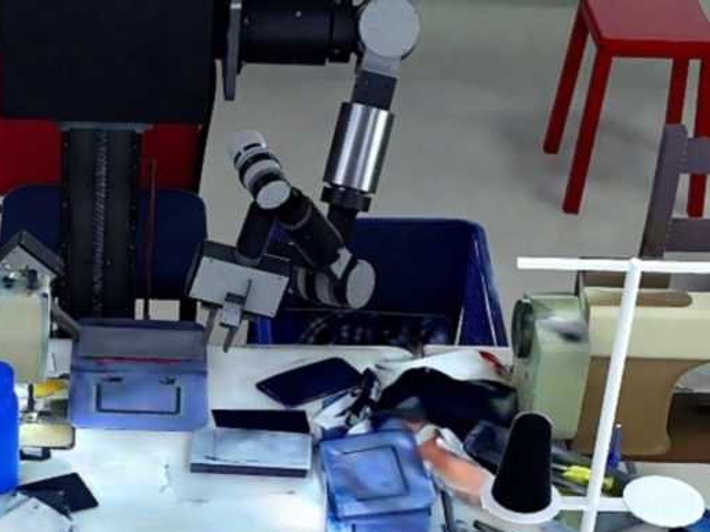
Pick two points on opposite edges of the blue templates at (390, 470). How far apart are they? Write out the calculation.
Actual size ≈ 14.3 cm
Endpoints: (327, 478), (425, 466)
Size in pixels = √((425 − 327)² + (478 − 466)²) = 99 px
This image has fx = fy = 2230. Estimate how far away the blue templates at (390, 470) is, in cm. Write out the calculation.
Depth = focal length × actual size / size in pixels = 2230 × 14.3 / 99 = 322.1 cm
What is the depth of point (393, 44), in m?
3.45
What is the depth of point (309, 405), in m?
3.31
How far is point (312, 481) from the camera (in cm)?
315.6
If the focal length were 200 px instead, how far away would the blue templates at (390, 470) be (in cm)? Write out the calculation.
Depth = focal length × actual size / size in pixels = 200 × 14.3 / 99 = 28.9 cm
